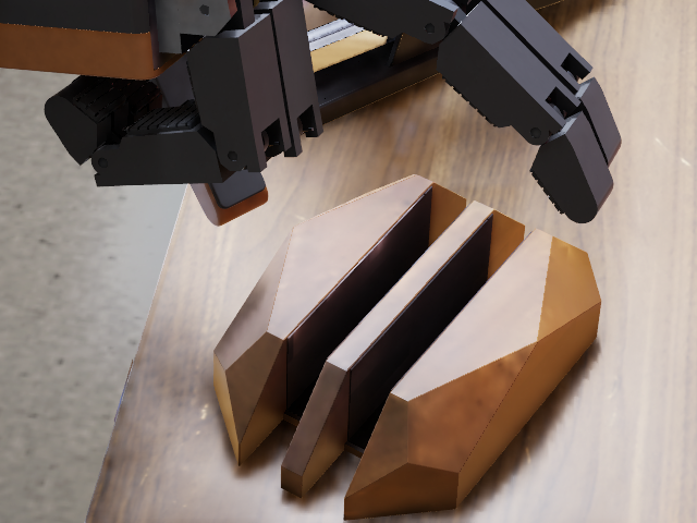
Measure the straight-line distance from the point at column 451, row 363 to the point at column 520, row 163. Answer in millimetres. 185
Tell me: the point at column 451, row 363 or the point at column 11, row 46, which is nearer the camera? point at column 11, row 46
What is the depth value of the point at column 599, row 471? Answer in millimetres. 1042
quick q: the point at column 520, row 163 farther from cam than the point at column 171, row 3? Yes
What's the depth to the point at column 551, row 351? Answer in millimetres. 1049
If you stretched a string from the point at column 169, row 376 straight to the point at column 551, row 351, how long would it be? Answer in millimetres. 162
Can you tell how far the point at column 169, row 376 is from the camera? Answer in millimetres. 1073
